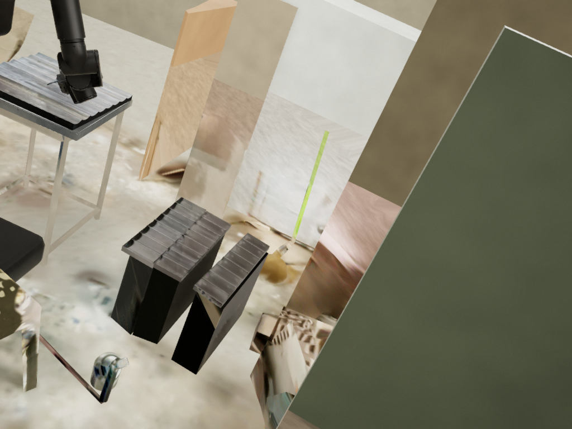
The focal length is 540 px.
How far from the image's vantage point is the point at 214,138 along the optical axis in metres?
3.013

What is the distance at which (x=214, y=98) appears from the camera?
2930 millimetres

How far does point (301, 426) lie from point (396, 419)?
229 millimetres

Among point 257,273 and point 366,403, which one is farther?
point 257,273

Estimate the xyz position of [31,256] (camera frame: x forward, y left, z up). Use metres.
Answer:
(2.176, 1.033, -0.169)

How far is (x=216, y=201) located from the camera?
10.330 ft

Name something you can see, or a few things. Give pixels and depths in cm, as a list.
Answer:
- spattered stool (14,307): 165.1 cm
- broom (270,272): 296.2 cm
- black cabinet (197,252): 222.6 cm
- black box (203,319): 210.5 cm
- silver spray gun (100,377): 197.1 cm
- beige frame stand (56,184): 220.5 cm

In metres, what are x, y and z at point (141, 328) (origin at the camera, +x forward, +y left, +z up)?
(2.260, 0.612, -0.482)

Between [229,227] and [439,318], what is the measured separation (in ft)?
5.126

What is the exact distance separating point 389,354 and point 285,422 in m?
0.333

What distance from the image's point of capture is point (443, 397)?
1.069 metres

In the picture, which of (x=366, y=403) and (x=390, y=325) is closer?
(x=390, y=325)

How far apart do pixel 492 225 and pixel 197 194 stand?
241.5cm

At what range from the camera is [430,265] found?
0.970 meters

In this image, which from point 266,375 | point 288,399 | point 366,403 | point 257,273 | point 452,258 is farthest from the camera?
point 257,273

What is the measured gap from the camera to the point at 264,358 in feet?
6.885

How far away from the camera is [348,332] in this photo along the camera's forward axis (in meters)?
1.087

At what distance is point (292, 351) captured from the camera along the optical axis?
6.570ft
